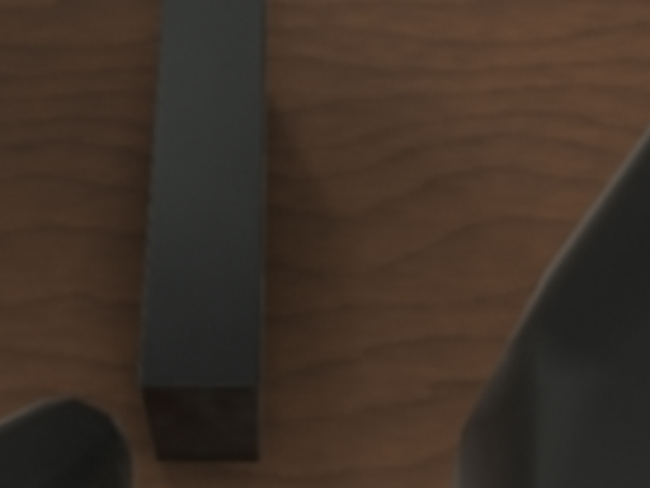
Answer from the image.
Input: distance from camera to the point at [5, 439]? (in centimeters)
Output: 9.8 cm.
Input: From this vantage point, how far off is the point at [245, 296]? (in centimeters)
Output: 13.6 cm.
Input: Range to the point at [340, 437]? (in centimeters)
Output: 15.5 cm.
